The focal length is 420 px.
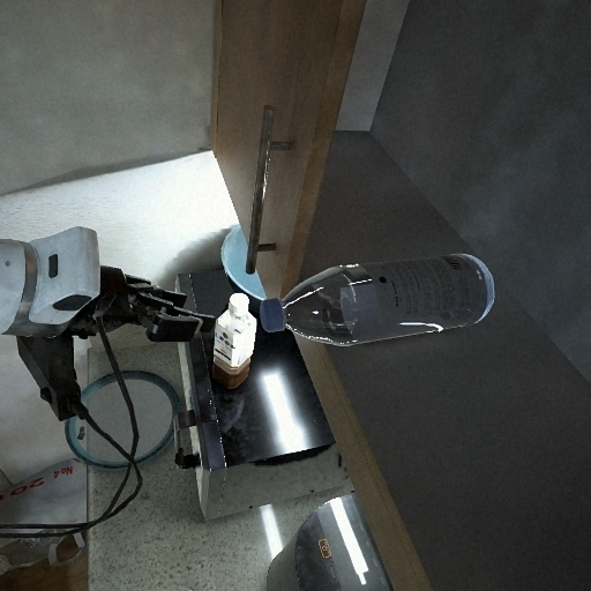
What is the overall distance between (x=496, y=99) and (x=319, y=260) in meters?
0.312

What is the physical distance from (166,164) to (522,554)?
2.627 feet

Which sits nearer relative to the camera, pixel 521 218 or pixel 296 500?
pixel 521 218

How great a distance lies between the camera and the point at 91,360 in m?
1.114

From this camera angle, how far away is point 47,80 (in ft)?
2.181

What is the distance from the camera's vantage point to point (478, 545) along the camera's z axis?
332 mm

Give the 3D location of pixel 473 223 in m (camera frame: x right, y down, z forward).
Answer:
(0.257, -0.104, 0.610)

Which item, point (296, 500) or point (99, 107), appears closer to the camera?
point (99, 107)

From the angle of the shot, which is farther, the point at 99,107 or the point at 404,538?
the point at 99,107

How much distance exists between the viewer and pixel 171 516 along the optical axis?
0.894 m

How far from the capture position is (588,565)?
336 millimetres

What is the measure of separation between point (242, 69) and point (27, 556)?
5.819 ft

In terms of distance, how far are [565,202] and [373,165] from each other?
34.2 centimetres

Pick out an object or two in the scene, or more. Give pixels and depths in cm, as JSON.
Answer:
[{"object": "water bottle", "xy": [356, 309], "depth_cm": 39.3}, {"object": "closed cabinet door", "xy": [289, 92], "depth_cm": 41.4}]

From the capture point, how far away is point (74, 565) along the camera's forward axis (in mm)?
1505

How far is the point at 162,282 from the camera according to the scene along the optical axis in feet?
3.439

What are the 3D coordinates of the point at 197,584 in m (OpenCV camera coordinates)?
(-0.189, 0.561, 0.821)

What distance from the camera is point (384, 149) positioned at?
0.802 meters
